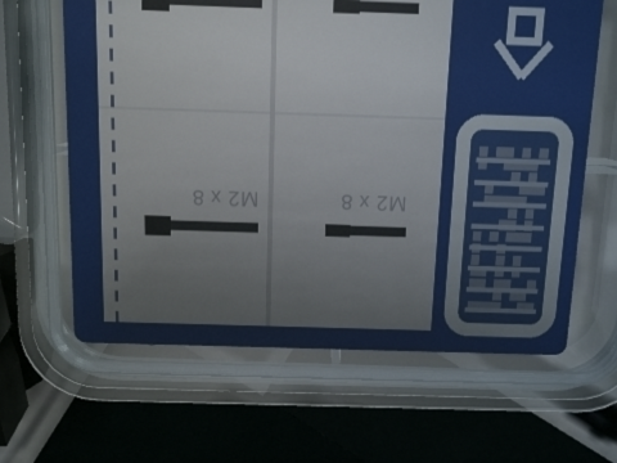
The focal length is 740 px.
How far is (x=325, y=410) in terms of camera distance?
4.15 inches

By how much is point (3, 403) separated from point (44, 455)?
0.110 feet

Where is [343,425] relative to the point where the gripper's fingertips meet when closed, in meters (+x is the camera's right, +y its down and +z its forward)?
(0.001, 0.022, 0.016)

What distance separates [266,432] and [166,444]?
14 millimetres

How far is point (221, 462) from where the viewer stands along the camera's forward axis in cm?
10.6

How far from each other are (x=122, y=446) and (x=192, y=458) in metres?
0.010

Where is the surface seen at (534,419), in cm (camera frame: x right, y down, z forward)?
(3.3, 2.7, 10.5)

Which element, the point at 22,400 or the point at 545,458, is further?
the point at 545,458

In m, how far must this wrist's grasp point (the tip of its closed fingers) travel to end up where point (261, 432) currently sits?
0.029

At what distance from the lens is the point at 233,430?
0.347 ft

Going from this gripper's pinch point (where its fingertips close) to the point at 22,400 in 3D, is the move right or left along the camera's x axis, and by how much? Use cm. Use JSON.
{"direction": "left", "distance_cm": 3.5}

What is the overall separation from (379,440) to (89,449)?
0.042 m

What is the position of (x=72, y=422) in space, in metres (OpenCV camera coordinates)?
(-0.034, 0.027, 0.106)

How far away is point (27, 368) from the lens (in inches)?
3.36

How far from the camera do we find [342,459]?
0.349 ft

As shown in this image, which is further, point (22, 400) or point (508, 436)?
point (508, 436)

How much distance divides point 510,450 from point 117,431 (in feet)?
0.186

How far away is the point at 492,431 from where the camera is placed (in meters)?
0.106

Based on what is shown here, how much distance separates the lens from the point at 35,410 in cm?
10.6

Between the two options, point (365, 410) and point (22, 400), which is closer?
point (22, 400)

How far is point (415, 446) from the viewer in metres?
0.106

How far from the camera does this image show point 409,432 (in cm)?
10.6

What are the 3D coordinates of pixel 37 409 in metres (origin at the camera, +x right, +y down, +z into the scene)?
(-0.039, 0.026, 0.106)
